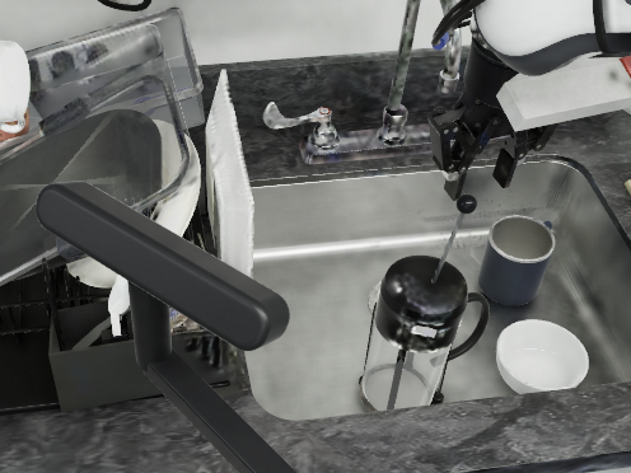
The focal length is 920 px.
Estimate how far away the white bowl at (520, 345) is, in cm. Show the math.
Actual span: about 12.1 cm
Edge pixels: (496, 360), (585, 349)
Span in pixels = sqrt((585 - 496)^2 + (360 - 349)^2) = 90 px
Distance = focal length * actual span / span in pixels = 920 * 12.1 / 90 = 123.7 cm
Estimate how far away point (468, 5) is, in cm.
64.6
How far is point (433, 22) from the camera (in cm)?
129.9
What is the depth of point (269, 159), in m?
1.314
